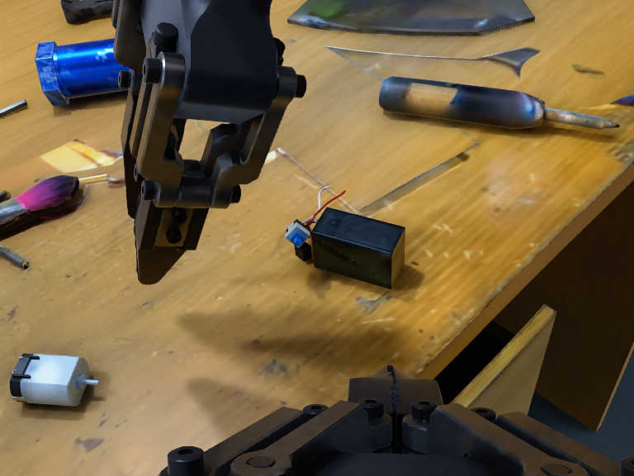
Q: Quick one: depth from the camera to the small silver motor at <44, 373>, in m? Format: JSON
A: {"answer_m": 0.290}
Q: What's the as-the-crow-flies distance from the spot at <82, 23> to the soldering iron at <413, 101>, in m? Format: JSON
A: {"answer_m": 0.266}
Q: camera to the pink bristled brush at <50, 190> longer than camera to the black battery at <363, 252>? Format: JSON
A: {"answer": true}
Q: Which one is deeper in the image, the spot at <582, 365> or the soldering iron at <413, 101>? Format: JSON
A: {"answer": "spot at <582, 365>"}
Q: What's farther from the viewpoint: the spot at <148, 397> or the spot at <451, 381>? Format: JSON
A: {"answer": "spot at <451, 381>"}
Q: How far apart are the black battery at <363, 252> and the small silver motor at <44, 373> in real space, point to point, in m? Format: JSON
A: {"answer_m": 0.142}
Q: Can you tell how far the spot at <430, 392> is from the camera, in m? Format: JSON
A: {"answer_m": 0.189}
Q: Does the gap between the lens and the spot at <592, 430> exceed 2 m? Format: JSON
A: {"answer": false}
